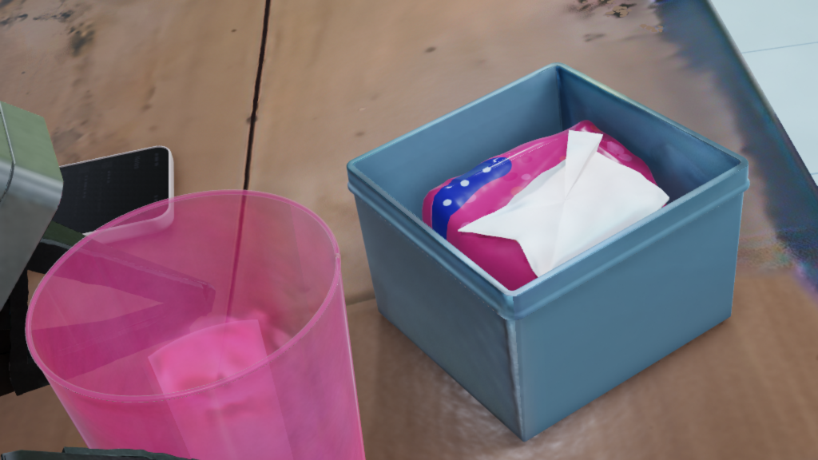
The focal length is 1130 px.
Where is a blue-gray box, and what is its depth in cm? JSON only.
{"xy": [564, 364], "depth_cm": 43.9}
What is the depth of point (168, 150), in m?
0.648
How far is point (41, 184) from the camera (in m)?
0.243
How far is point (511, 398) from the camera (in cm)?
44.0
